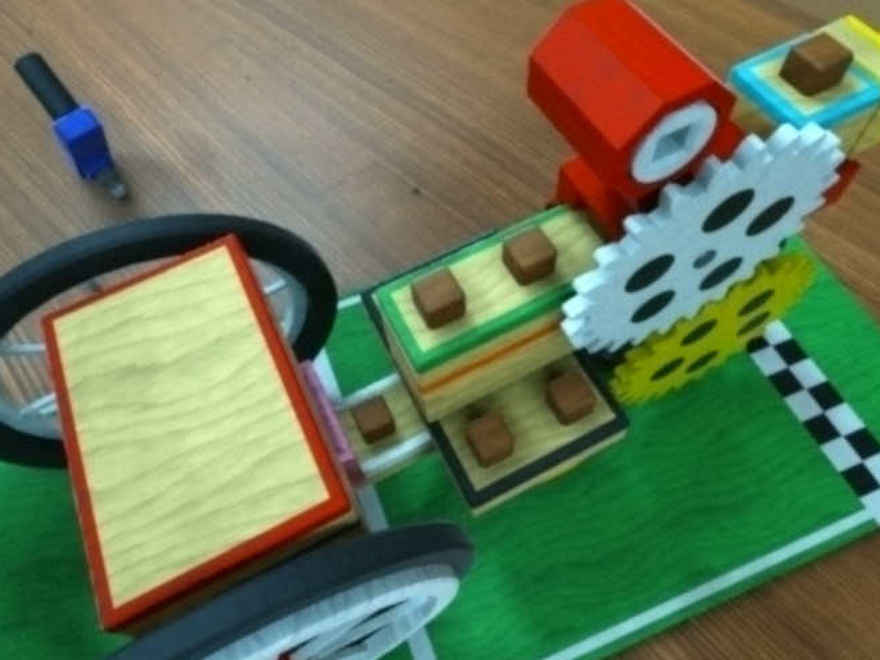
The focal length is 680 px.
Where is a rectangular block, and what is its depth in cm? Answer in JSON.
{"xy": [200, 352], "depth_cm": 19.5}
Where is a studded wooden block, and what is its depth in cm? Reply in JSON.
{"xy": [533, 409], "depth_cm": 24.3}
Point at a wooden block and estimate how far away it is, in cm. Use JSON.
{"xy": [456, 392], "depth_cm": 23.2}
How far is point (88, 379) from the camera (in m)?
0.194
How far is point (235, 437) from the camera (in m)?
0.181
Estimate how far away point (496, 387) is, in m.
0.246
